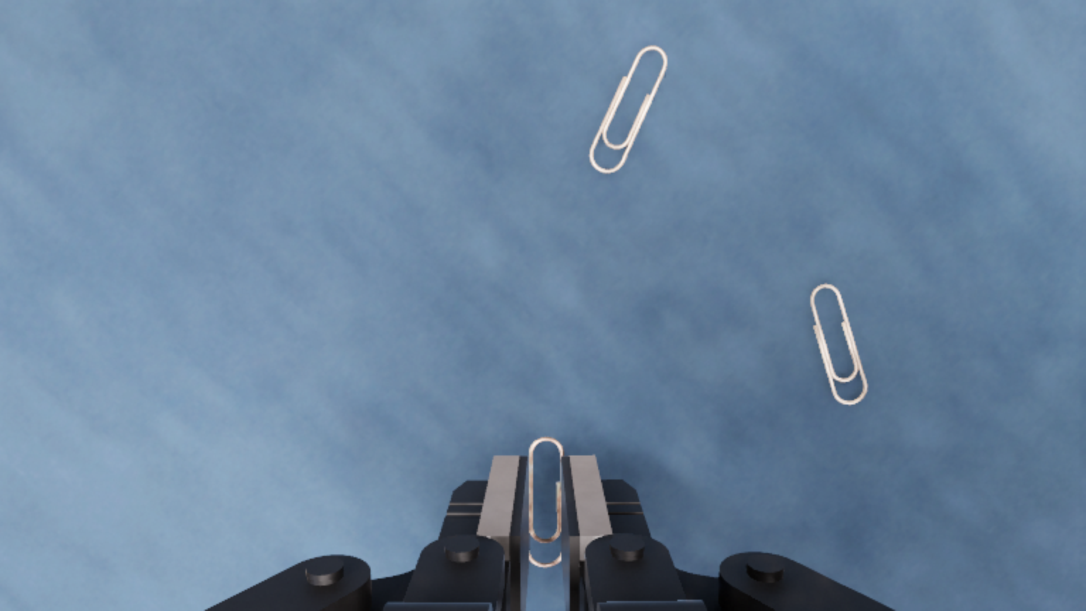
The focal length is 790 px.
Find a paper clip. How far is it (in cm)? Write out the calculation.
Position in the image: (624, 79)
Endpoints: (599, 172), (657, 46)
Apparent size = sqrt((657 - 599)^2 + (172 - 46)^2) = 139 px
Physical size ≈ 2.8 cm
Depth = focal length * physical size / apparent size = 790 * 2.8 / 139 = 15.9 cm
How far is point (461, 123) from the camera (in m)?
0.164
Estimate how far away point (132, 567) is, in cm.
18.2
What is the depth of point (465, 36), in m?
0.161
